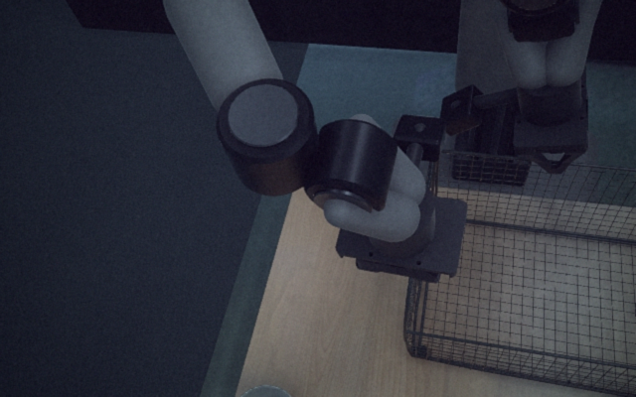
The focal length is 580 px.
A straight line from the black wire basket at 421,353 to the spot at pixel 1,61 would be 6 ft long.
The z-distance from the camera to the black wire basket at 421,353 is 2 ft.
The camera is separated from the spot at pixel 153,223 by 5 ft.
The z-distance from the camera to the spot at pixel 444,154 is 4 ft.
